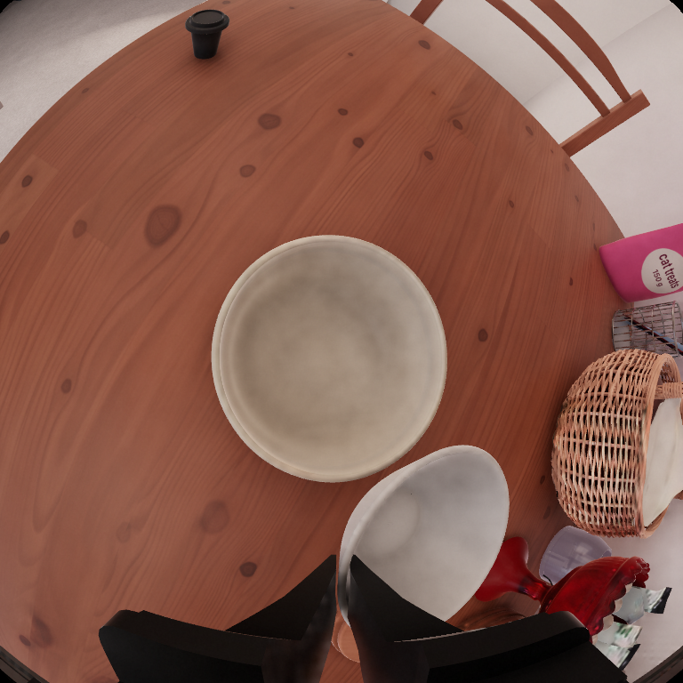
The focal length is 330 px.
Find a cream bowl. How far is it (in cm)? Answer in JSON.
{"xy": [307, 362], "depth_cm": 19.9}
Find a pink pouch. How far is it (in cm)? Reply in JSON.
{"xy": [646, 277], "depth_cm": 30.7}
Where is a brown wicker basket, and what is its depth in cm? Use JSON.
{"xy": [615, 357], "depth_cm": 24.3}
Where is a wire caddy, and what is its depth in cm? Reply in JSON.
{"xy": [618, 342], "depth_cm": 35.0}
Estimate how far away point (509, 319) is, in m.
0.269
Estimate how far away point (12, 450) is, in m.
0.129
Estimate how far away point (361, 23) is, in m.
0.254
